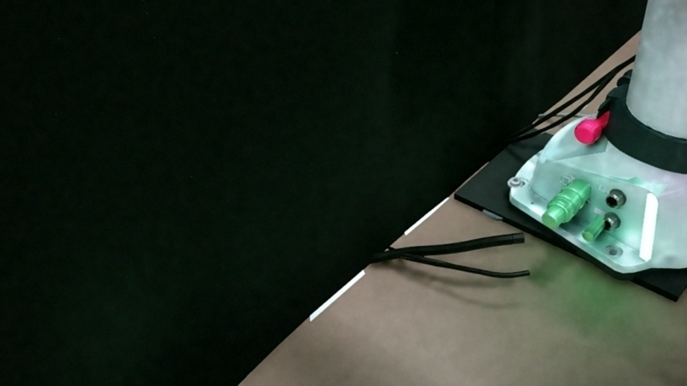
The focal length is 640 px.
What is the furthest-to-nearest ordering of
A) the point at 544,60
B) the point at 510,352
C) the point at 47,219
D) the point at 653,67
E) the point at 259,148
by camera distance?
the point at 544,60 → the point at 510,352 → the point at 653,67 → the point at 259,148 → the point at 47,219

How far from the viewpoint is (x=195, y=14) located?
400mm

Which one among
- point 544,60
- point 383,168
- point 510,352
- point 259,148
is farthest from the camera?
point 544,60

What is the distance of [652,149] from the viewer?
564 millimetres

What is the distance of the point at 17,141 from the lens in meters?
0.343

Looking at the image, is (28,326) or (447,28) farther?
(447,28)

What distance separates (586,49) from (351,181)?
47.8cm

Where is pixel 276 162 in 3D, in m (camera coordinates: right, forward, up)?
(-0.054, 0.507, 0.024)

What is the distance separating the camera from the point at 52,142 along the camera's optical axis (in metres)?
0.359

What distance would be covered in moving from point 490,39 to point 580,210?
204mm

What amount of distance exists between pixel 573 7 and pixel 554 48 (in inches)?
2.20

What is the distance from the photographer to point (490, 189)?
2.432 feet

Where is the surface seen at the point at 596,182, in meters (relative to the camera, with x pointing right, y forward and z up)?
(0.248, 0.624, 0.010)

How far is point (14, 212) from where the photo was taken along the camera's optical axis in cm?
35.5

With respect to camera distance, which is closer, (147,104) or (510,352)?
(147,104)

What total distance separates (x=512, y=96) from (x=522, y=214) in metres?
0.156

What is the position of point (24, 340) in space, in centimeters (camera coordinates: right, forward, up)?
(-19.3, 38.4, -8.9)

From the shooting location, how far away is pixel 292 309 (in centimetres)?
60.7

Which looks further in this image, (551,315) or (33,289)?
(551,315)

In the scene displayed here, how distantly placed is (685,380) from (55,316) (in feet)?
1.635

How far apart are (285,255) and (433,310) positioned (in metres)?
0.163

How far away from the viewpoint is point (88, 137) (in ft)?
1.228

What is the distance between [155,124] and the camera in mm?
407
